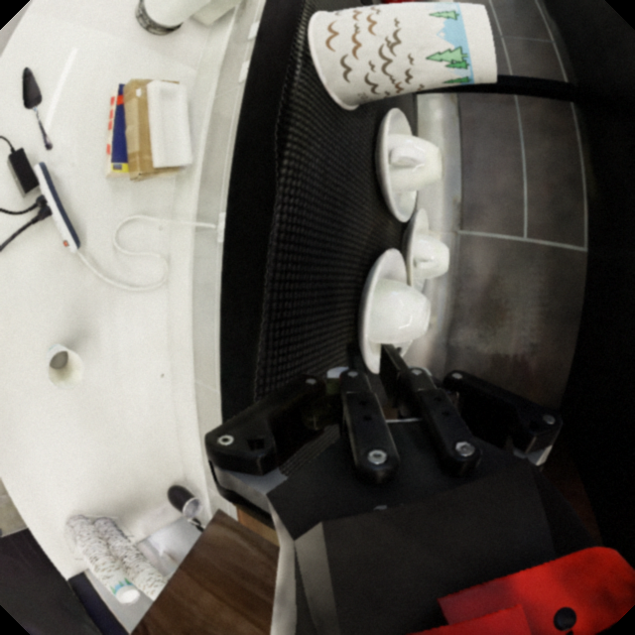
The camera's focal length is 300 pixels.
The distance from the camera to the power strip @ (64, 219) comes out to 44 cm.
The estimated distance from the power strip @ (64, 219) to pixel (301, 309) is 62 cm.
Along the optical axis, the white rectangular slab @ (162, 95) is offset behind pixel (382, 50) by 37 cm.
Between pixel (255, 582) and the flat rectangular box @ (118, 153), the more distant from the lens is the flat rectangular box @ (118, 153).
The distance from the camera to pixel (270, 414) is 10 cm.
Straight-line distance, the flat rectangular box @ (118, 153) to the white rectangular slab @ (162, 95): 17 cm.
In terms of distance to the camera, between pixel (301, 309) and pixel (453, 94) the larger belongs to pixel (453, 94).
